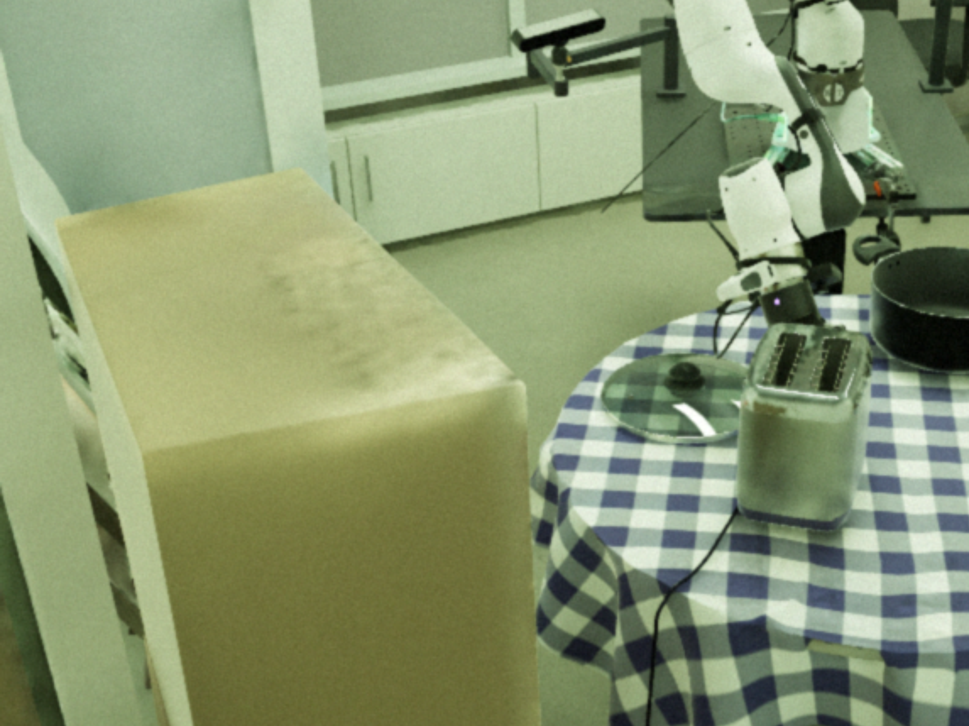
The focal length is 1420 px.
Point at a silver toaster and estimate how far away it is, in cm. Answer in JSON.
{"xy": [797, 390], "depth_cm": 175.2}
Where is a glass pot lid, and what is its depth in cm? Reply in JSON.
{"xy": [680, 400], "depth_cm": 204.3}
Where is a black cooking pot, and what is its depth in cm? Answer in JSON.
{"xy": [932, 303], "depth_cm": 231.4}
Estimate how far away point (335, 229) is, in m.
1.33
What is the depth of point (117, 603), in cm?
204.9
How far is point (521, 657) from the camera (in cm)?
118.0
